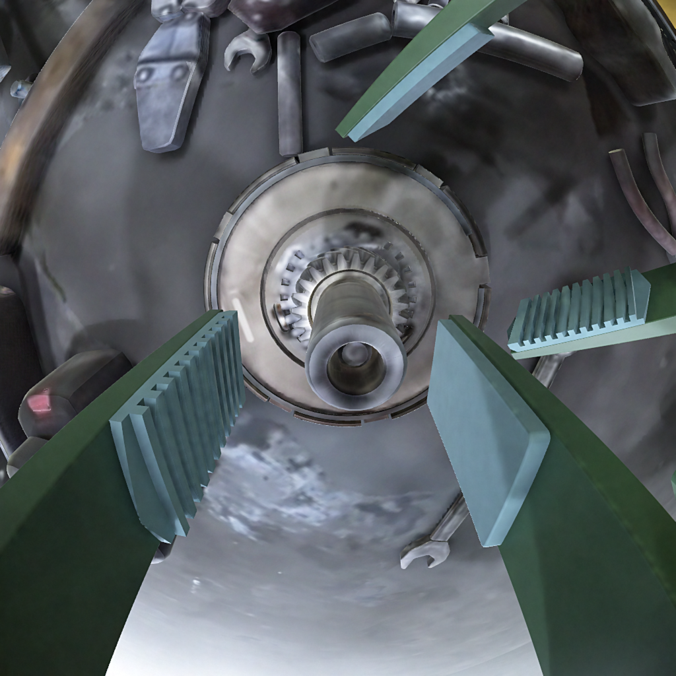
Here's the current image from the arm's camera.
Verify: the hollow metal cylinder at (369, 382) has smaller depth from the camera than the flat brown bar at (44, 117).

Yes

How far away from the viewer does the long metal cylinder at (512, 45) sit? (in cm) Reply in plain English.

Around 11.0 centimeters.

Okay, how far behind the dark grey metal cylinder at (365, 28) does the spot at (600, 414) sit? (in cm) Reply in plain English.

Depth difference is 9.4 centimeters.

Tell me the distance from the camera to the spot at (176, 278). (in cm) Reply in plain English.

Approximately 17.3 centimeters.

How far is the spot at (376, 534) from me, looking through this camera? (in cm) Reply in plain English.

24.6 centimeters from the camera.

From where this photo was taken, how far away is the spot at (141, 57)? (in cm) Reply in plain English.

The camera is 11.4 centimeters from the spot at (141, 57).

